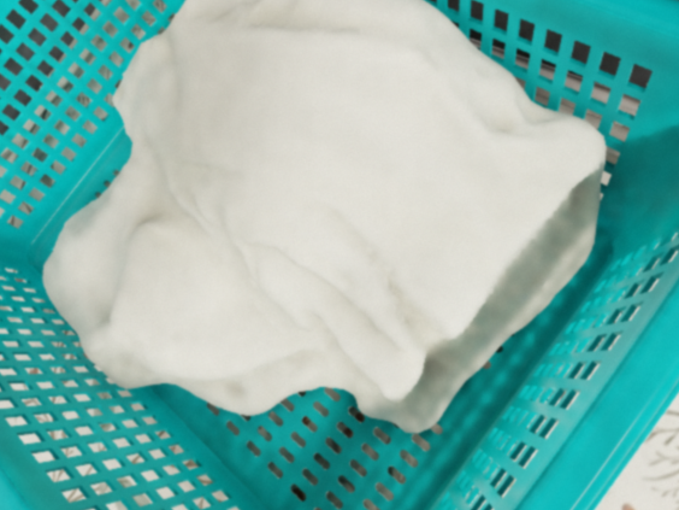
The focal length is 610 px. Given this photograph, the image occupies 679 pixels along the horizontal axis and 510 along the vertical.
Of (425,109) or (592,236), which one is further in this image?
(592,236)

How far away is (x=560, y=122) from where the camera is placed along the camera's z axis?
231mm

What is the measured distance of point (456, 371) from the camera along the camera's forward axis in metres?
0.26

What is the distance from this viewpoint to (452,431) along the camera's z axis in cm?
26.8

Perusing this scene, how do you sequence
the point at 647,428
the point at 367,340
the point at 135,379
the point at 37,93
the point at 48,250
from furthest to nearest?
the point at 48,250, the point at 37,93, the point at 135,379, the point at 367,340, the point at 647,428

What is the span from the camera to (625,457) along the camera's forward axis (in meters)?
0.16

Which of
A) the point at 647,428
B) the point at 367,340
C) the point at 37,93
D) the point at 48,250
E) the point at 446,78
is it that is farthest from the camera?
the point at 48,250

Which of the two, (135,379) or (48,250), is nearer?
(135,379)

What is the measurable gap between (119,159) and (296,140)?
0.621 feet

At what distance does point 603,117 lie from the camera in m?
0.23

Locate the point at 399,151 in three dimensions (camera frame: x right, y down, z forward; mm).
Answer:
(22, -38, 224)

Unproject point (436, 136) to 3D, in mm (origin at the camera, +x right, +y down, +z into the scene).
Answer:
(35, -43, 225)

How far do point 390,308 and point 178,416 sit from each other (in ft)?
0.46

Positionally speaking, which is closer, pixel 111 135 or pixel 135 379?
pixel 135 379

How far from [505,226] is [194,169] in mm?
127

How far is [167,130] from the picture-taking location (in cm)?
24.9

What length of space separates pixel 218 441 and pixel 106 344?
0.242ft

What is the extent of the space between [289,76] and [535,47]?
0.09m

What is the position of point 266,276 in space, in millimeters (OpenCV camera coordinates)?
(-30, 9, 249)

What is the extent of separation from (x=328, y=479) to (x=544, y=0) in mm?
212

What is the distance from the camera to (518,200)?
0.23m

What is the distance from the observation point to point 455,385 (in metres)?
0.26

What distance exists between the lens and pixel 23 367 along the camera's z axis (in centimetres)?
27.0
